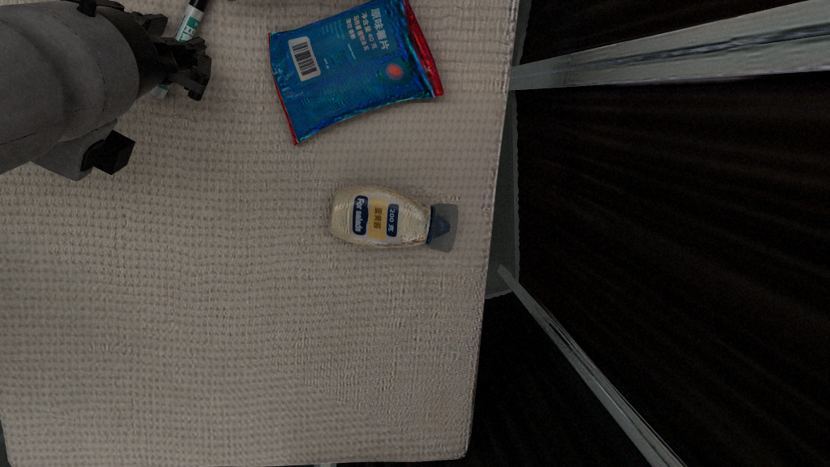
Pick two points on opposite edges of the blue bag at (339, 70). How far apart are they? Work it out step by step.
Physical size ≈ 17.1 cm
Opposite edges: (276, 91), (426, 42)
Size in pixels = sqrt((426 - 276)^2 + (91 - 42)^2) = 158 px
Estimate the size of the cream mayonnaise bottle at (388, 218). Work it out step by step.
Physical size ≈ 11.6 cm
Opposite edges: (330, 210), (431, 225)
Size in pixels = sqrt((431 - 330)^2 + (225 - 210)^2) = 102 px
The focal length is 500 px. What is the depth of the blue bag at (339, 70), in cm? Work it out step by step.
Distance = focal length * physical size / size in pixels = 500 * 17.1 / 158 = 54.1 cm
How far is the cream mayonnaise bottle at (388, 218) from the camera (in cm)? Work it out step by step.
Distance = focal length * physical size / size in pixels = 500 * 11.6 / 102 = 56.9 cm
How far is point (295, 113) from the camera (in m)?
0.545
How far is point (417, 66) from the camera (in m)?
0.544
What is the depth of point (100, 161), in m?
0.414
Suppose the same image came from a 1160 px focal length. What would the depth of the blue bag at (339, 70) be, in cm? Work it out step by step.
Distance = focal length * physical size / size in pixels = 1160 * 17.1 / 158 = 125.5 cm
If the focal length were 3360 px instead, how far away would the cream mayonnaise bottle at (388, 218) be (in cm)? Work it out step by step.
Distance = focal length * physical size / size in pixels = 3360 * 11.6 / 102 = 382.1 cm
